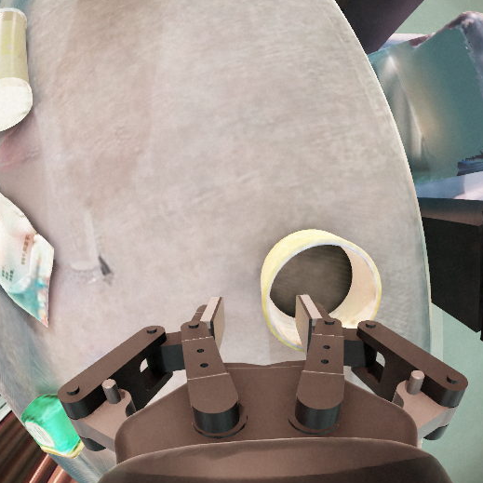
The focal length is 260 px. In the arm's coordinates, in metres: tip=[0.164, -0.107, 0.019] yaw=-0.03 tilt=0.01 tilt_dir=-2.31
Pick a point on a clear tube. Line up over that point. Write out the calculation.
Clear tube: pixel (10, 110)
Where the gripper would land: (258, 280)
Offset right in the picture ≈ -0.256 m
Offset up in the picture ≈ 0.192 m
Picture right, in the arm's axes = (cos(yaw), sin(yaw)) = (cos(-0.03), sin(-0.03)) = (1.000, -0.030)
Picture up, in the arm's axes = (-sin(yaw), cos(yaw)) = (0.030, 1.000)
Move = offset right × picture right + offset up × picture up = -0.256 × (1.000, -0.030) + 0.192 × (0.030, 1.000) = (-0.250, 0.200) m
Target = tip + move = (0.164, -0.107) + (-0.250, 0.200) = (-0.086, 0.093) m
Length of the move = √((-0.250)² + 0.200²) = 0.320 m
Already lined up (within 0.02 m)? 0.320 ≥ 0.02, so no
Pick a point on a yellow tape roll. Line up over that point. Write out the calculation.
Yellow tape roll: pixel (367, 280)
Where the gripper would land: (258, 280)
Offset right in the picture ≈ 0.082 m
Offset up in the picture ≈ 0.008 m
Picture right, in the arm's axes = (cos(yaw), sin(yaw)) = (cos(-0.03), sin(-0.03)) = (1.000, -0.030)
Picture up, in the arm's axes = (-sin(yaw), cos(yaw)) = (0.030, 1.000)
Move = offset right × picture right + offset up × picture up = 0.082 × (1.000, -0.030) + 0.008 × (0.030, 1.000) = (0.082, 0.006) m
Target = tip + move = (0.164, -0.107) + (0.082, 0.006) = (0.246, -0.101) m
Length of the move = √(0.082² + 0.006²) = 0.082 m
Already lined up (within 0.02 m)? 0.082 ≥ 0.02, so no
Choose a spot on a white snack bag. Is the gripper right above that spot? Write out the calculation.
White snack bag: pixel (2, 239)
Where the gripper would land: (258, 280)
Offset right in the picture ≈ -0.271 m
Offset up in the picture ≈ 0.054 m
Picture right, in the arm's axes = (cos(yaw), sin(yaw)) = (cos(-0.03), sin(-0.03)) = (1.000, -0.030)
Picture up, in the arm's axes = (-sin(yaw), cos(yaw)) = (0.030, 1.000)
Move = offset right × picture right + offset up × picture up = -0.271 × (1.000, -0.030) + 0.054 × (0.030, 1.000) = (-0.269, 0.062) m
Target = tip + move = (0.164, -0.107) + (-0.269, 0.062) = (-0.105, -0.045) m
Length of the move = √((-0.269)² + 0.062²) = 0.276 m
Lined up (within 0.02 m)? 0.276 ≥ 0.02, so no
